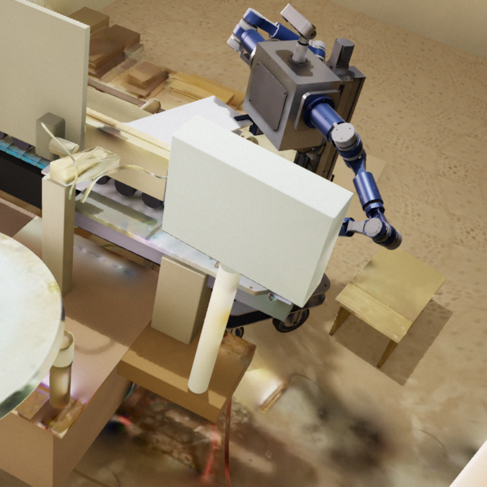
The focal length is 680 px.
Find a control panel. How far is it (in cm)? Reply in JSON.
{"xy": [282, 206], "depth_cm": 157.6}
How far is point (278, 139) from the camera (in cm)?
236.1
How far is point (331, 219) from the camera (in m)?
1.52
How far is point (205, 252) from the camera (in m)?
1.82
